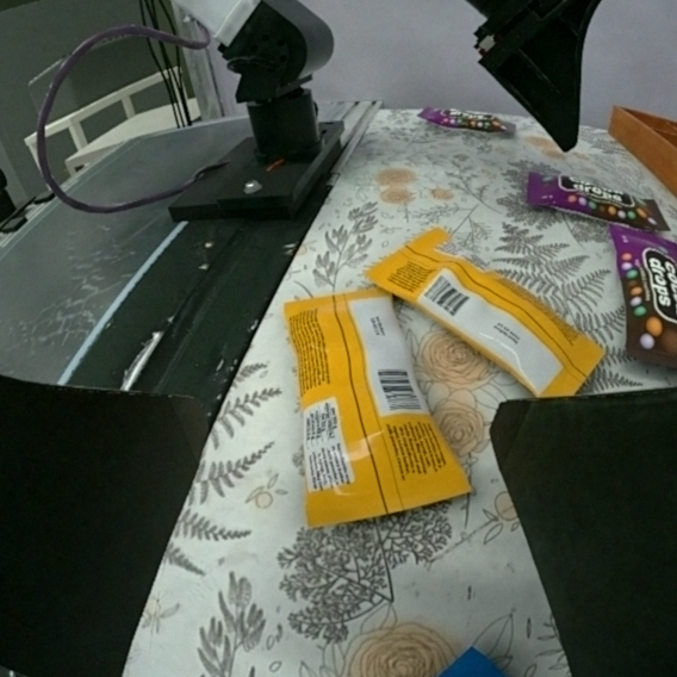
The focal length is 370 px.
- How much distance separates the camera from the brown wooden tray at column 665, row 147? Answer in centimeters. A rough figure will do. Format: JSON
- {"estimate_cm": 27}
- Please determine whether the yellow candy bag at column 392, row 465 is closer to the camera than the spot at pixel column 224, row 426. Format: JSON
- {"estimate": true}
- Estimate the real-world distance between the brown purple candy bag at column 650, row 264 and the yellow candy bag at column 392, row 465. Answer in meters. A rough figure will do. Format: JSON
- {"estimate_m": 0.21}
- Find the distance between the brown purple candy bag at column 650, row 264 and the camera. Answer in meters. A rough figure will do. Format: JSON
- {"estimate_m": 0.18}
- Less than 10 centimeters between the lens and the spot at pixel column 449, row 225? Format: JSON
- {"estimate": false}
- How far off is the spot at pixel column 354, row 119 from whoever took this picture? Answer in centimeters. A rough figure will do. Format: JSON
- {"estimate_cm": 47}
